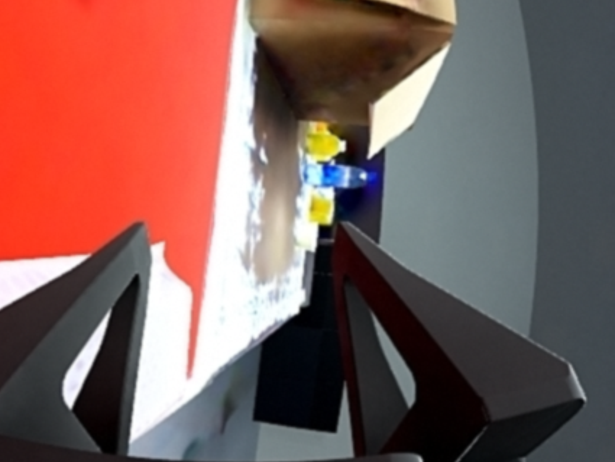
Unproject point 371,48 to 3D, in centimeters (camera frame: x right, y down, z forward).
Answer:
(9.7, -25.9, 56.9)

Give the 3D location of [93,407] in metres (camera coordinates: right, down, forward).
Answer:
(-0.049, 0.043, 0.086)

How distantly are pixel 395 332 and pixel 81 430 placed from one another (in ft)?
0.197

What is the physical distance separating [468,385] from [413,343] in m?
0.018

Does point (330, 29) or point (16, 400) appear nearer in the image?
point (16, 400)

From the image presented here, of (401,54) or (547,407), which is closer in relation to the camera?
(547,407)

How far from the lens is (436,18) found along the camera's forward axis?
0.480 m

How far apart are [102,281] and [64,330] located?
0.059 feet

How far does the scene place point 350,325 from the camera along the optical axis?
0.106 metres

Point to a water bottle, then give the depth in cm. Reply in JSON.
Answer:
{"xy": [356, 175], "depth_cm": 119.1}

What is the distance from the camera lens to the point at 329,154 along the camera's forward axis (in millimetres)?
1195

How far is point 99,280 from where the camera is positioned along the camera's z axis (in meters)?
0.074

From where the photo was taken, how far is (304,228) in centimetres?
111.6

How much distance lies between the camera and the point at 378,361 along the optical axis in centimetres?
10.2

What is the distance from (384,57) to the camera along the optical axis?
592 millimetres

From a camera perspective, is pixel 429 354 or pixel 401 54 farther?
pixel 401 54

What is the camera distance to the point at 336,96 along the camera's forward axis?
0.789 m

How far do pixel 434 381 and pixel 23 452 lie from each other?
55mm
